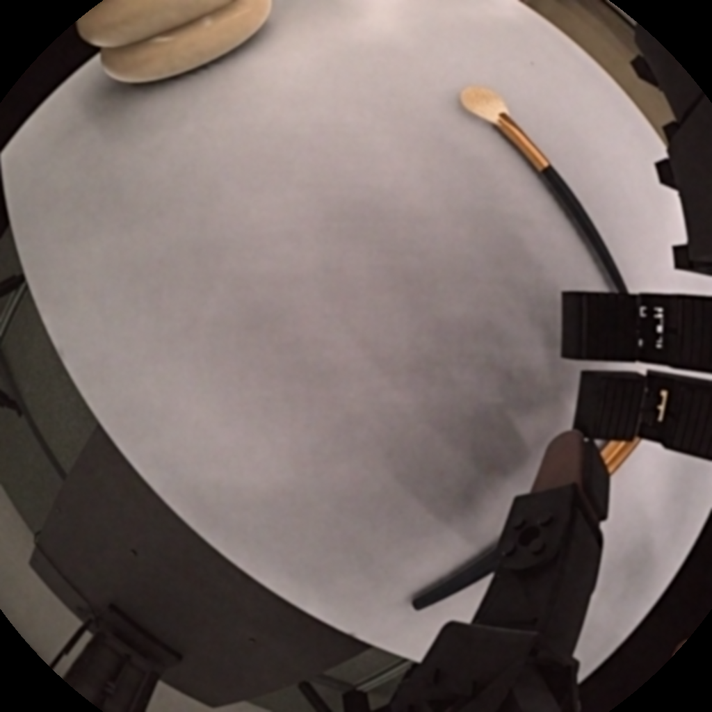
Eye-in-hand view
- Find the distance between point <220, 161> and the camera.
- Point <220, 161> sits about 0.095 meters away.
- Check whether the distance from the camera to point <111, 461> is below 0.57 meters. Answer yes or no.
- yes
